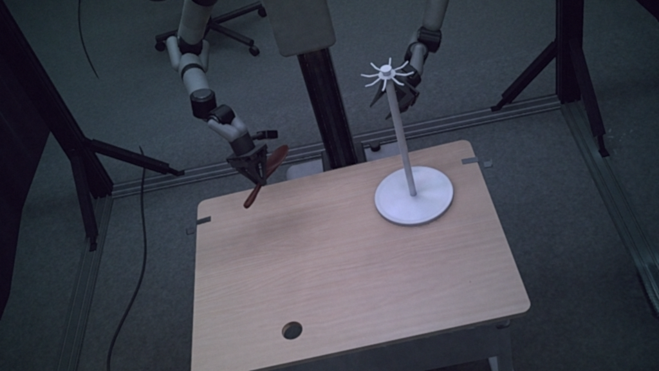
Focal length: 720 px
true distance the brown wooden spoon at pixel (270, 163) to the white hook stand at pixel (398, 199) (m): 0.35
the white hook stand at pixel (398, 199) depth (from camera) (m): 1.91
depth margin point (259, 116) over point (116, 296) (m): 0.59
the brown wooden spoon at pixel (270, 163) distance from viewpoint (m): 1.90
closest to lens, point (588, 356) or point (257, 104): point (588, 356)
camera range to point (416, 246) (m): 1.81
